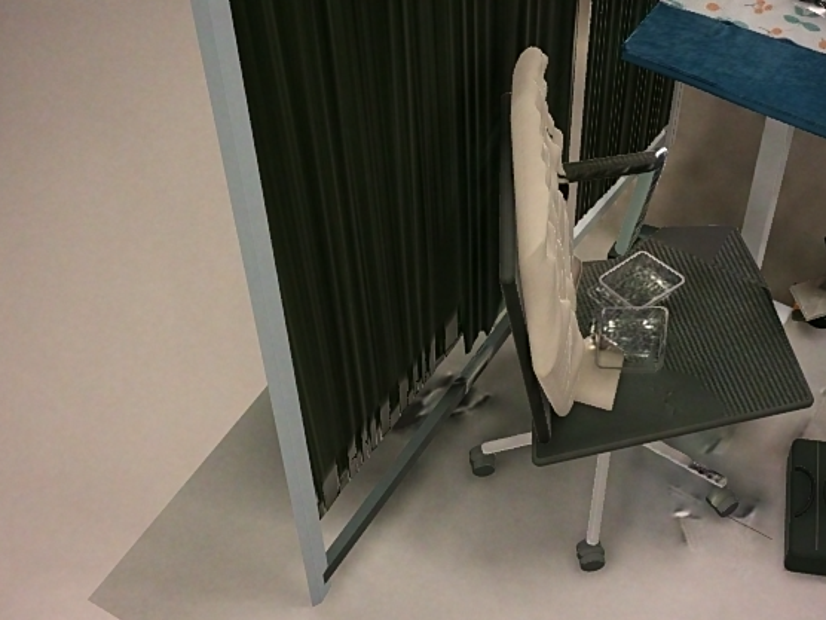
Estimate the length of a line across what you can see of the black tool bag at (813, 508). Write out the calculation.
True size ≈ 28.5 cm
Edges: (812, 575), (816, 440)
Size in pixels = √((816 − 812)² + (575 − 440)²) = 135 px
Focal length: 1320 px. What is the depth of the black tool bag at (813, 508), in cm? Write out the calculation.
Depth = focal length × true size ÷ size in pixels = 1320 × 28.5 ÷ 135 = 278.7 cm
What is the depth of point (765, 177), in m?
2.734
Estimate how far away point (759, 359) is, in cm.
247.5
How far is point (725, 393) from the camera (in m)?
2.430
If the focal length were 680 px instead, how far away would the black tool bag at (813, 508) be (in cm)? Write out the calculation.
Depth = focal length × true size ÷ size in pixels = 680 × 28.5 ÷ 135 = 143.6 cm
